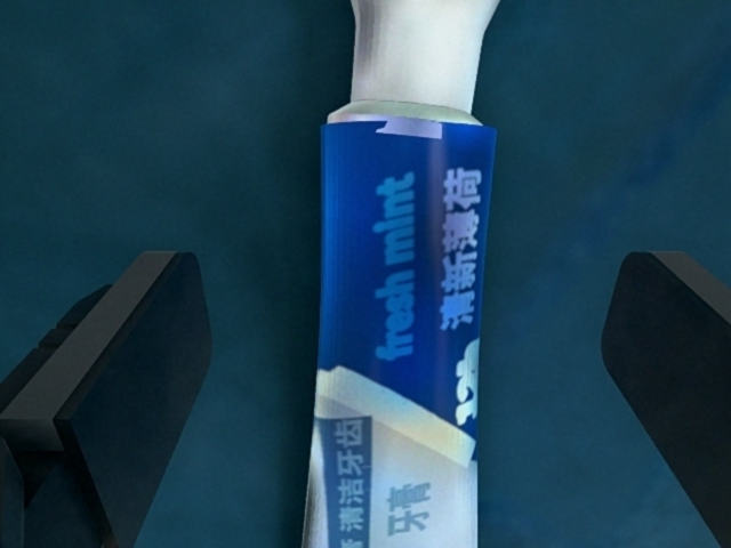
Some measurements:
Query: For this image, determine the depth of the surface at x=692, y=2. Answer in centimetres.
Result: About 11.9 cm
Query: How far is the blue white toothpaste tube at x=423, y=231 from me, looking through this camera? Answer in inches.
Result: About 3.8 in
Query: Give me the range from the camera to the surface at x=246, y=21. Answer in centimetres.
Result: About 12.1 cm
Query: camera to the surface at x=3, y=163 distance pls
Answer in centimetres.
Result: About 12.7 cm
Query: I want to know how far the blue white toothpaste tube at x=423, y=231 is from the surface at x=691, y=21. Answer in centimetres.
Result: About 8.7 cm
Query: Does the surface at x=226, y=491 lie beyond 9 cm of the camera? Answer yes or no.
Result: Yes
